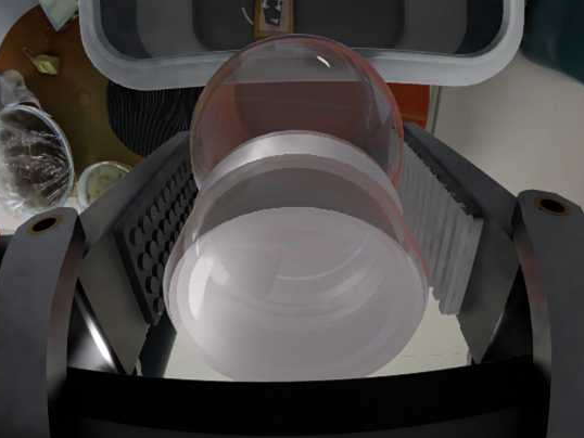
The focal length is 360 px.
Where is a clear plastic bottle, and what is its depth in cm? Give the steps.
Location: (315, 271)
Edges: (165, 267), (426, 267)
Size in pixels = 426 - 165 = 261 px
Physical size ≈ 2.7 cm
Depth = focal length × physical size / size in pixels = 360 × 2.7 / 261 = 3.7 cm
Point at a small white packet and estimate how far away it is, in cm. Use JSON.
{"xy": [270, 5], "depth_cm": 35.8}
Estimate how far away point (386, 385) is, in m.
0.027
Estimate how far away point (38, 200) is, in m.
0.438
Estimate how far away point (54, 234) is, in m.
0.041
